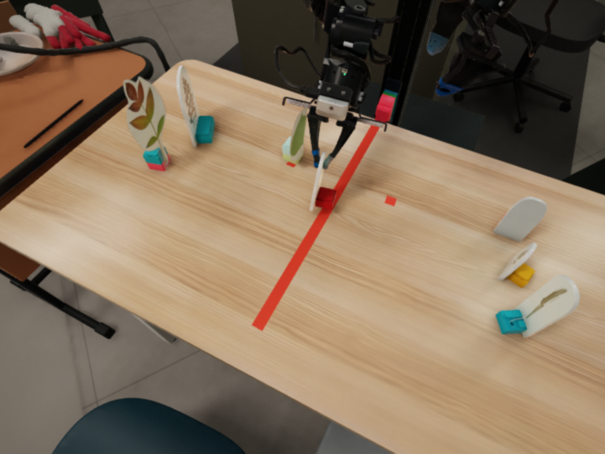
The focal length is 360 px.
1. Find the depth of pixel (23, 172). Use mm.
746 millimeters
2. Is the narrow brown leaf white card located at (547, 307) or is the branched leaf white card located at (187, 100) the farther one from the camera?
the branched leaf white card
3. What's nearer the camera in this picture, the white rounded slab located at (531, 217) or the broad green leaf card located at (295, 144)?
the white rounded slab
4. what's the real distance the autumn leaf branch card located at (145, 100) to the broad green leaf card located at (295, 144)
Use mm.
270 millimeters
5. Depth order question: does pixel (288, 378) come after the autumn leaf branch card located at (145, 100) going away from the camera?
no
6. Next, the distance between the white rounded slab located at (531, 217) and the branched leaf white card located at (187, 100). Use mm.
667 millimeters
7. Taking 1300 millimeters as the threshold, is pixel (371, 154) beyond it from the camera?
no
